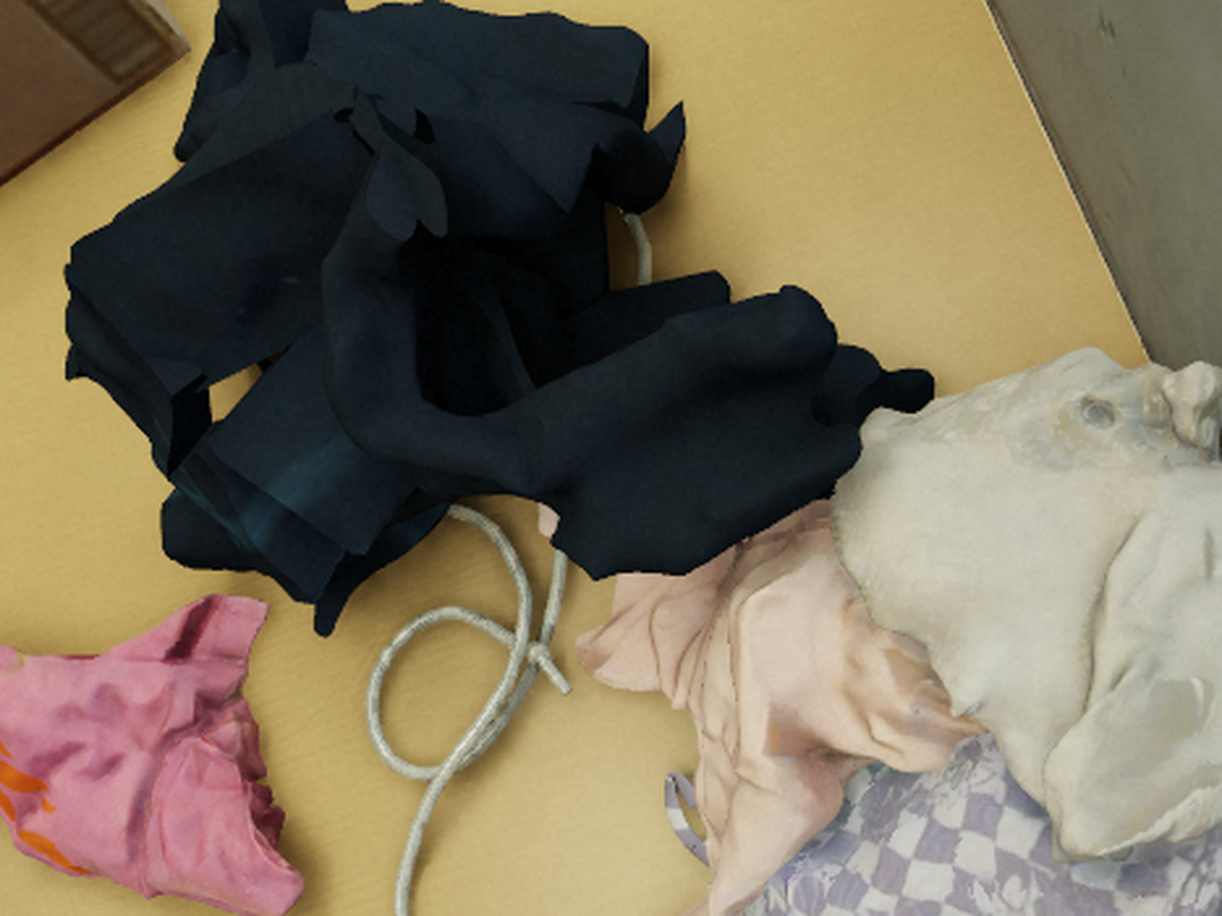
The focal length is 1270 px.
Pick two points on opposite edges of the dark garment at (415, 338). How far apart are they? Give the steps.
Actual size ≈ 34.4 cm
Endpoints: (165, 553), (682, 110)
Apparent size = √((682 - 165)² + (553 - 110)²) = 681 px
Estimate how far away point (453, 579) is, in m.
0.631
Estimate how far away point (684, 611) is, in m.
0.585
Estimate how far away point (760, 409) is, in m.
0.485
